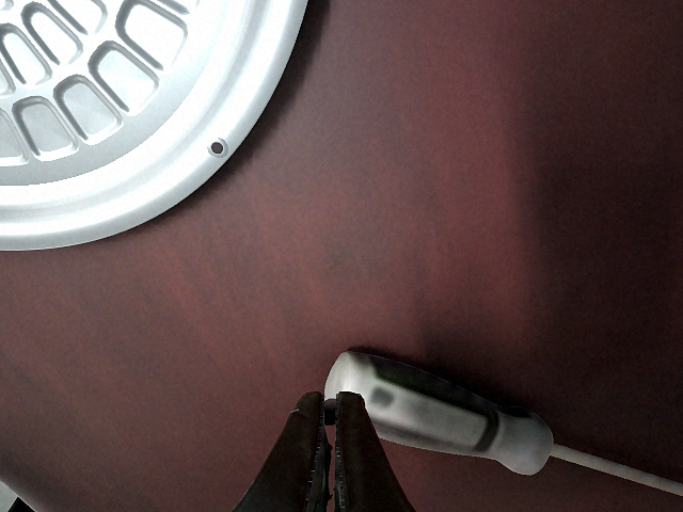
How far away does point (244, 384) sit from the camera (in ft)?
0.554

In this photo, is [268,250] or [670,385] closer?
[268,250]

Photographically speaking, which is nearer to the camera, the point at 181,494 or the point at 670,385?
the point at 670,385

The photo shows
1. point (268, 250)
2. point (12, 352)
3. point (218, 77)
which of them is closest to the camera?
point (218, 77)

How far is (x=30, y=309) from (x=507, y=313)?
16.7cm

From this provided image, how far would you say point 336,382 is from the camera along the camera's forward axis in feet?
0.476

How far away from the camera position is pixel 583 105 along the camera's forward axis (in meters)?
0.118

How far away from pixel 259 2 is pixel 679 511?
28.8 centimetres

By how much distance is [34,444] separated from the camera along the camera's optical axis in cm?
18.5

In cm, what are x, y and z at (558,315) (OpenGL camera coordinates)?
(7.7, -2.1, -15.3)

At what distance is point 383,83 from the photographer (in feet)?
0.376

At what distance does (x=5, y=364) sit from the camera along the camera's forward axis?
16.2 centimetres

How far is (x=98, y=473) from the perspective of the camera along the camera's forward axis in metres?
0.195

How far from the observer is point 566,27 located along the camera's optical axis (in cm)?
10.8

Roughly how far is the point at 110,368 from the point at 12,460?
8.0 centimetres

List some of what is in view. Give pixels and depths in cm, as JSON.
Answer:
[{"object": "screwdriver", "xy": [400, 415], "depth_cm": 14.2}]

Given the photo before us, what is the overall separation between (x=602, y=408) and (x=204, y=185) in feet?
0.580

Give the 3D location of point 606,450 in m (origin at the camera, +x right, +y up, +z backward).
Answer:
(0.117, -0.086, -0.191)
